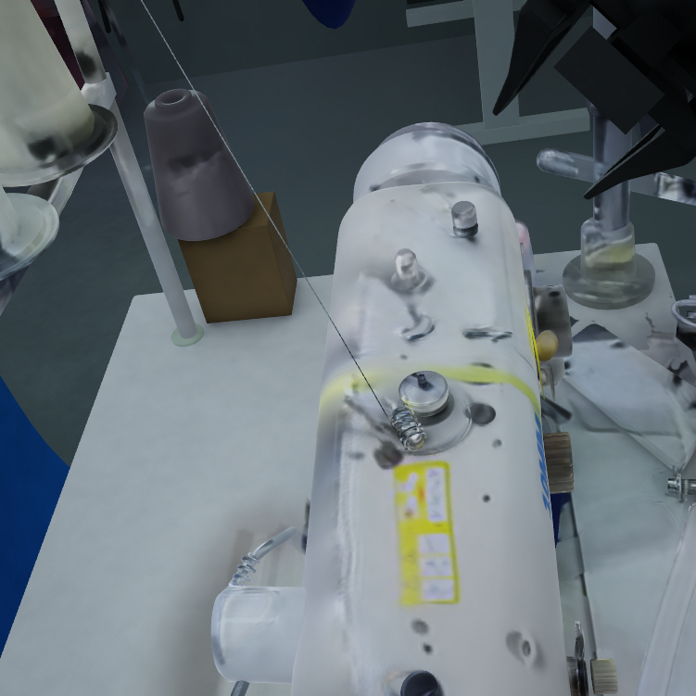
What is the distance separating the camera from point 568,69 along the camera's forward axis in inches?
15.85

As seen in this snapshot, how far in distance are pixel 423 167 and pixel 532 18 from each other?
19.5 cm

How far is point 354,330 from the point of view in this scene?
553 mm

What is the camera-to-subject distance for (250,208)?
89.6 cm

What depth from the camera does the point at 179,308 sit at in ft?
3.048

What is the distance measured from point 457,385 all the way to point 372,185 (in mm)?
216

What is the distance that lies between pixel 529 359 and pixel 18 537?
77.8cm

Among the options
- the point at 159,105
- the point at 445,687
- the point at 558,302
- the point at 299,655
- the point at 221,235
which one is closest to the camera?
the point at 445,687

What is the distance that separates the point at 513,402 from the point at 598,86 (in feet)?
0.560

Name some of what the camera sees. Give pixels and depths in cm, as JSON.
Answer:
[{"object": "white flat strip", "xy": [669, 619], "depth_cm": 63.8}, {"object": "thread stand", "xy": [101, 101], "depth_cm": 76.6}, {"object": "white flat slab", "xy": [646, 410], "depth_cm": 76.7}, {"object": "sewing machine tension knob", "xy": [605, 682], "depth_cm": 41.2}, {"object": "white sewing machine", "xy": [442, 340], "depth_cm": 53.1}]

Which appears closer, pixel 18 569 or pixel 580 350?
pixel 580 350

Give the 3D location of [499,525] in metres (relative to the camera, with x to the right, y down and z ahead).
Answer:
(0.069, 0.081, 0.436)

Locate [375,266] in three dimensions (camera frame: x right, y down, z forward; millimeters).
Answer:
(17, -51, 592)

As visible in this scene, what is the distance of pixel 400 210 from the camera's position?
2.077 ft

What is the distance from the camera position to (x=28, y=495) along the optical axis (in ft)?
3.736

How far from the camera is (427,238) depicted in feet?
1.986

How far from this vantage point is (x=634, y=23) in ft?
1.350

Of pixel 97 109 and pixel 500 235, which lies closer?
pixel 500 235
